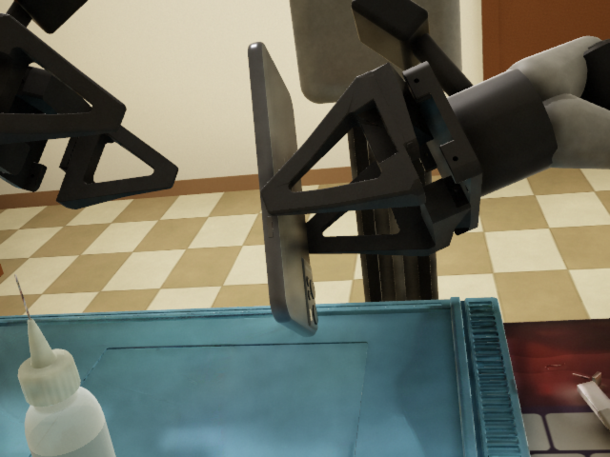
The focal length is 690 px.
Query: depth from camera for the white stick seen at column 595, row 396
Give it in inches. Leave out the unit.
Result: 15.1
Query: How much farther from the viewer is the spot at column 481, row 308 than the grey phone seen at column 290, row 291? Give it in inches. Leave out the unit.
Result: 5.5
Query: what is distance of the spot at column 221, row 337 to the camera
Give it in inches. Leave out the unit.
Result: 19.5
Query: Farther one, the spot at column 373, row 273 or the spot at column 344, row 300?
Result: spot at column 344, row 300
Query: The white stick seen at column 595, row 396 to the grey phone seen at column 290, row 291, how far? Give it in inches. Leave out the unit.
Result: 7.3
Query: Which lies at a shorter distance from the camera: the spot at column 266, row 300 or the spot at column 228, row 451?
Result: spot at column 228, row 451
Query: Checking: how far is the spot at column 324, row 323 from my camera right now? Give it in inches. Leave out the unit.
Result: 19.5
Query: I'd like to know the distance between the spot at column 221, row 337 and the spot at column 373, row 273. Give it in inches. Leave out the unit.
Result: 17.9
